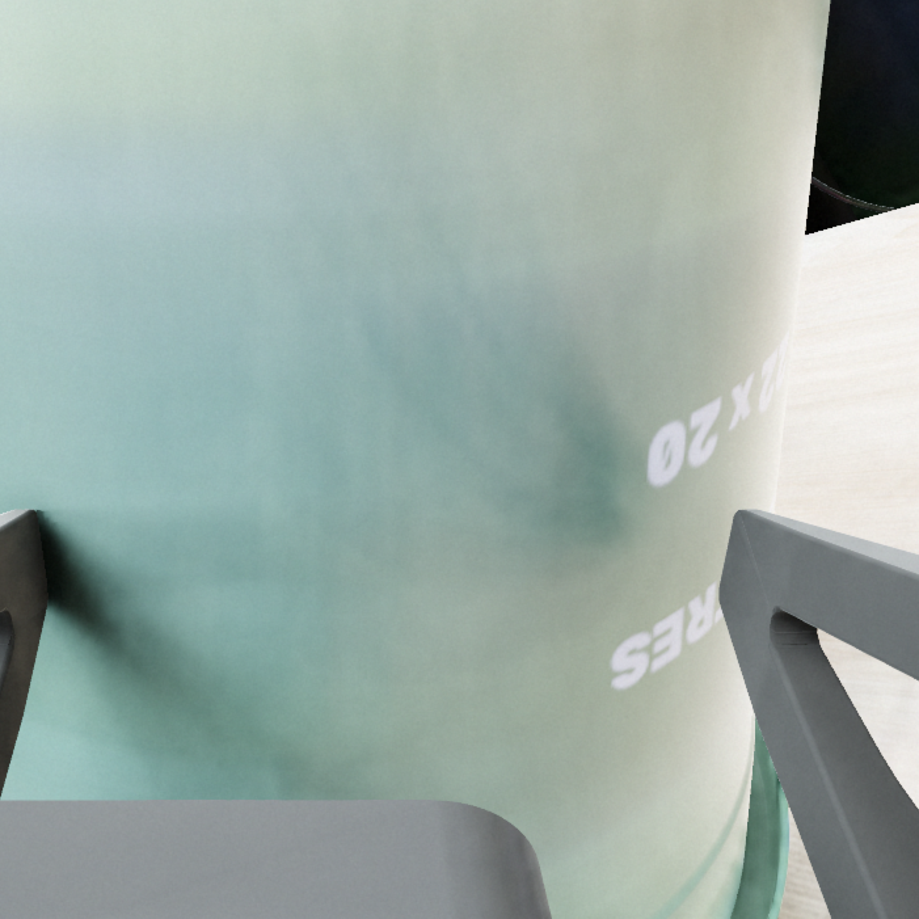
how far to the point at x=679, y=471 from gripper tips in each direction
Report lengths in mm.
40 mm to the right, 8 mm up, 8 mm forward
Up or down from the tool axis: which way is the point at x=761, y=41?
up
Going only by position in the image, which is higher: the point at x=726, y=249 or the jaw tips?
the point at x=726, y=249
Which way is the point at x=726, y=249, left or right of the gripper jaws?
right
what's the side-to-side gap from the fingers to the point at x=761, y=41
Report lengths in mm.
44 mm to the right
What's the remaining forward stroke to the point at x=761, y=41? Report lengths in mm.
approx. 14 mm
